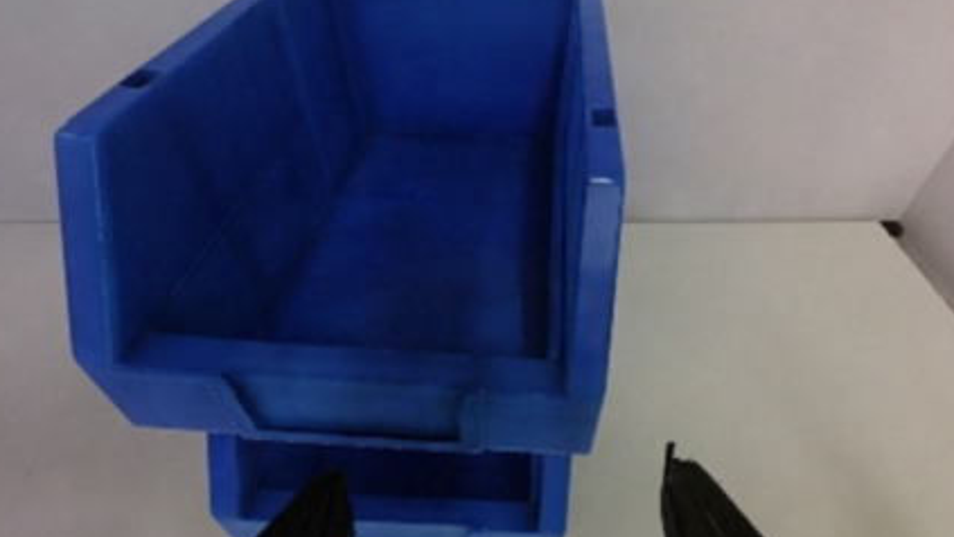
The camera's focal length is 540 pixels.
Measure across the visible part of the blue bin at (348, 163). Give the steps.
Actual size ≈ 15.0 cm
Edges: (56, 171), (622, 209)
Size in pixels = √((622 − 56)² + (209 − 171)²) = 567 px
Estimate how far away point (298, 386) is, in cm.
15.9
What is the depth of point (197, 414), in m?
0.17
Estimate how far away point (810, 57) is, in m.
0.54
